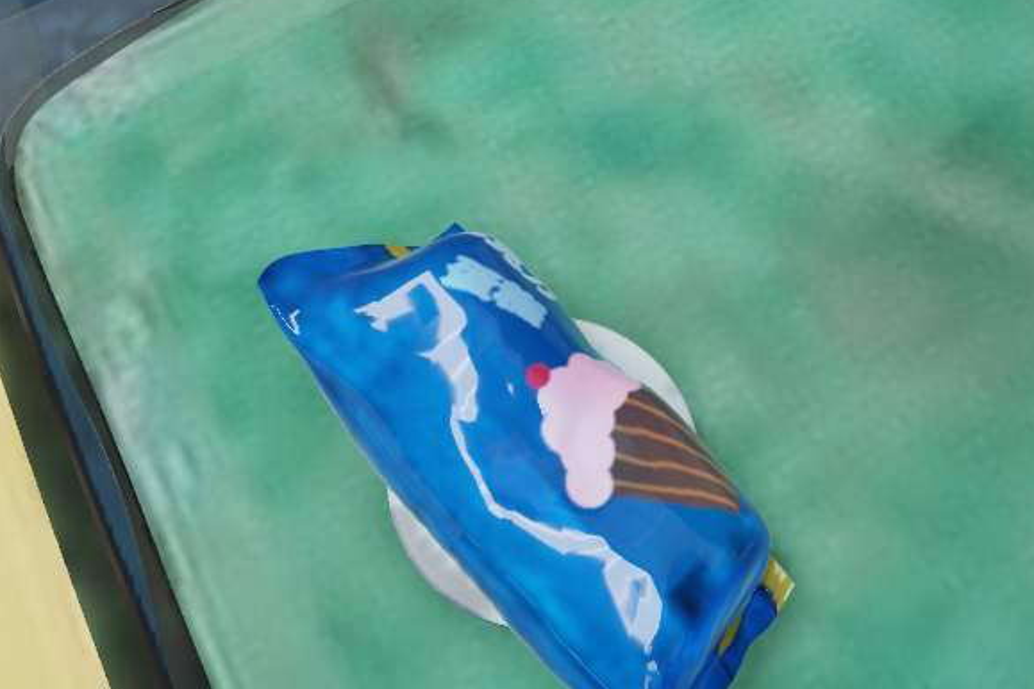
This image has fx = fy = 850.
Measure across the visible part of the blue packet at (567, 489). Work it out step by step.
True size ≈ 10.9 cm
Edge pixels: (356, 246), (732, 679)
Size in the image = √((732 - 356)² + (679 - 246)²) = 573 px
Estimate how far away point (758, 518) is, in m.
0.15
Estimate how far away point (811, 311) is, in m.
0.20
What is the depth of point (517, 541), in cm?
14.2
